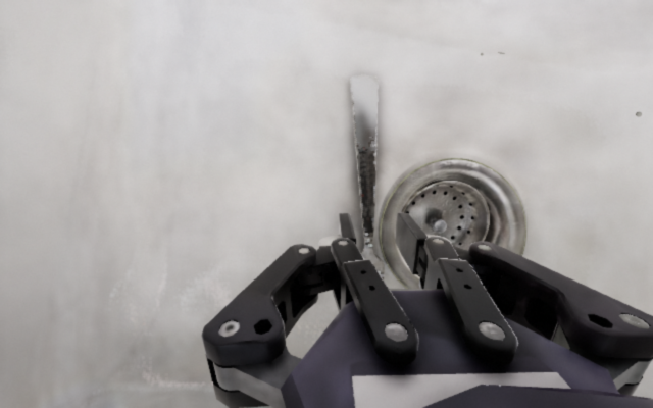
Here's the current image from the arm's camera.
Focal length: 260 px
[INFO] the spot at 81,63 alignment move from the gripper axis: Left 0.17 meters, up 0.10 meters.
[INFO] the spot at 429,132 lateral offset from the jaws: Right 0.05 meters.
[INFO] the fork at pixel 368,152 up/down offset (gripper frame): Up 0.04 meters.
